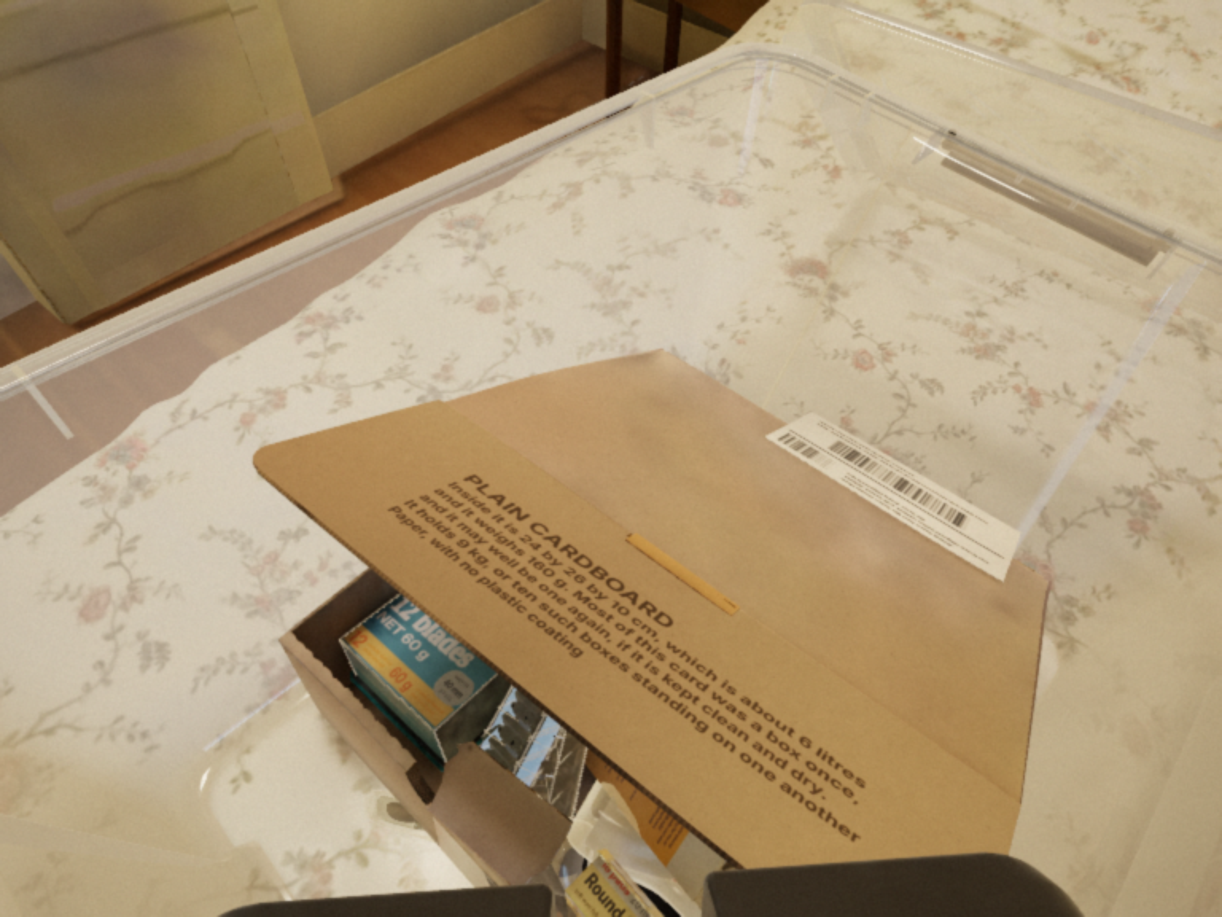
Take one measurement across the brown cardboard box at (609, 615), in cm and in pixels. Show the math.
Physical size ≈ 41.0 cm
Opposite edges: (282, 636), (1049, 588)
Size in pixels = sqrt((1049 - 282)^2 + (636 - 588)^2) = 769 px
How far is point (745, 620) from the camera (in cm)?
28.6
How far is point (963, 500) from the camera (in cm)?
50.2
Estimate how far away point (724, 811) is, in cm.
20.8
